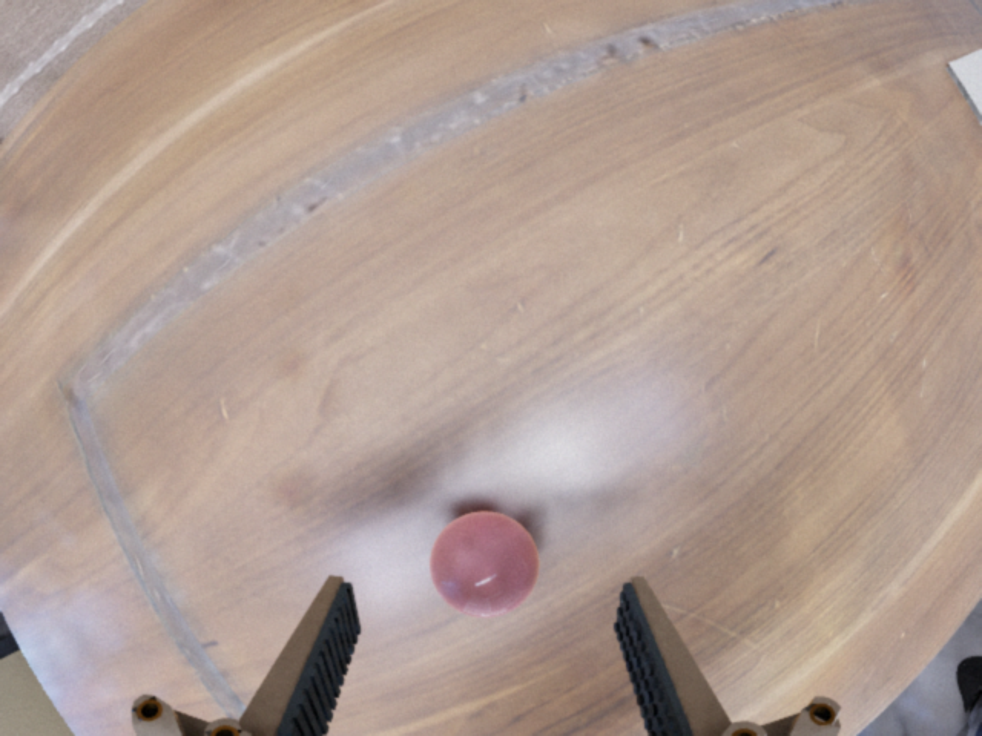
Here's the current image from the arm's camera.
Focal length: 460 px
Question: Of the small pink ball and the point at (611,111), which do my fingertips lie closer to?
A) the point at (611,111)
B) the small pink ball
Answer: B) the small pink ball

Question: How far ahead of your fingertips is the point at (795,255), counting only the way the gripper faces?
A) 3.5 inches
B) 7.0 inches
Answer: A) 3.5 inches

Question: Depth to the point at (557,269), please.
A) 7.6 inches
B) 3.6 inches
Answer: A) 7.6 inches

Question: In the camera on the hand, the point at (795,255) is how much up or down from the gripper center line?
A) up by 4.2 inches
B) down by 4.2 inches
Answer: A) up by 4.2 inches

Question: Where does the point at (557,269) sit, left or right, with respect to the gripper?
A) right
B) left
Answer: A) right

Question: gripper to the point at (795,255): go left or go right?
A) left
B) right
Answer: B) right

